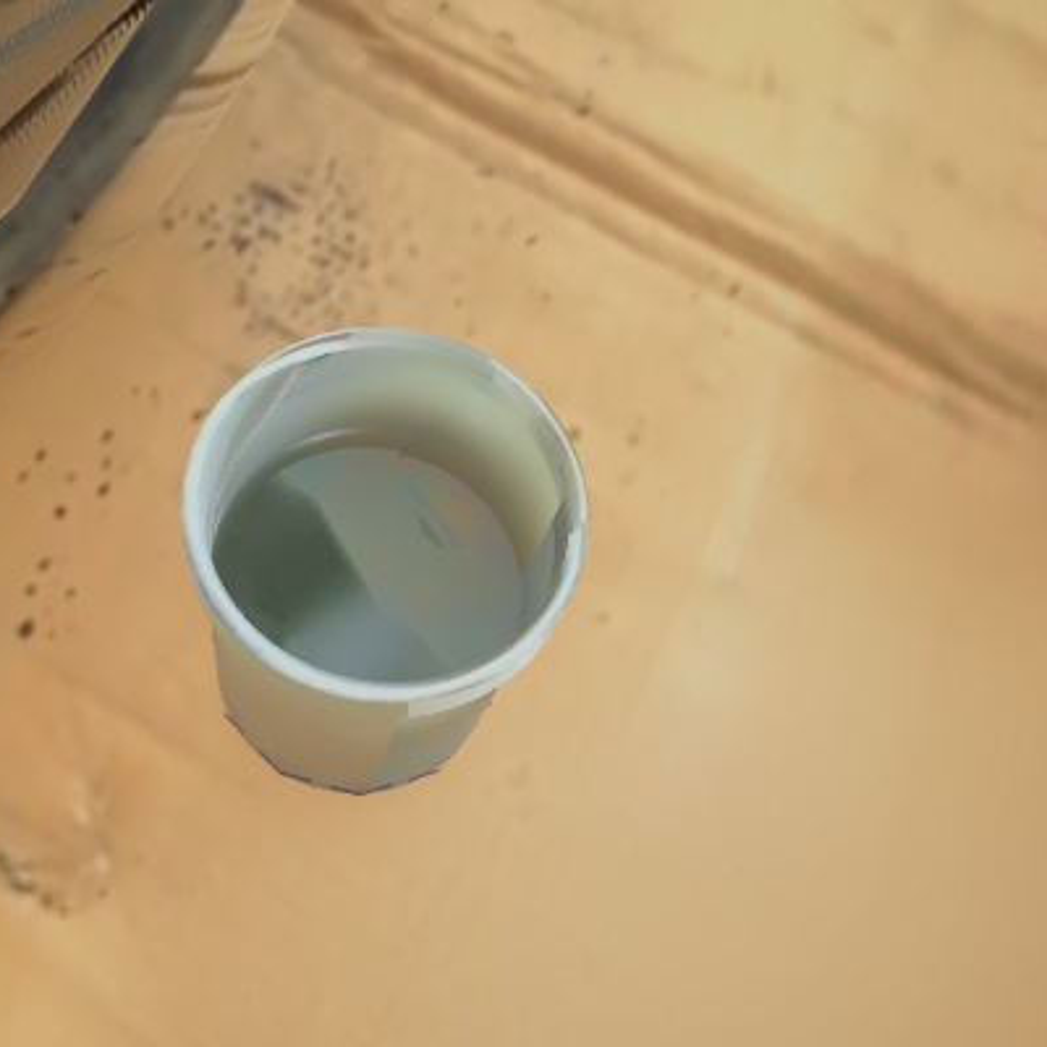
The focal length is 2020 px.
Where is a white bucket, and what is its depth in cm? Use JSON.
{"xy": [359, 503], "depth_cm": 67.8}
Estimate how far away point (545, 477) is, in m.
0.624
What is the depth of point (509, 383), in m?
0.617
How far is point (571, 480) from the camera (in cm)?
60.5
